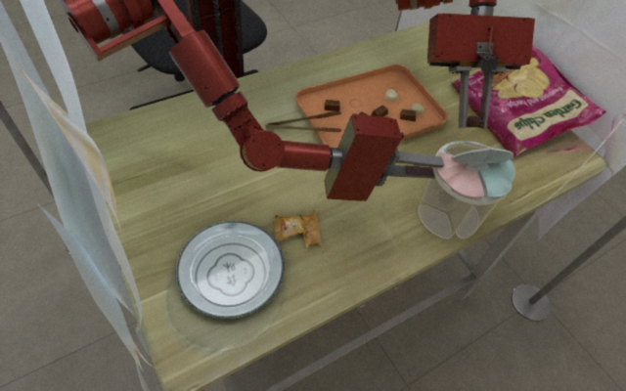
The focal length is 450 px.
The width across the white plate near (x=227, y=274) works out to 185 mm.
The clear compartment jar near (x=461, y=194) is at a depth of 740 mm.
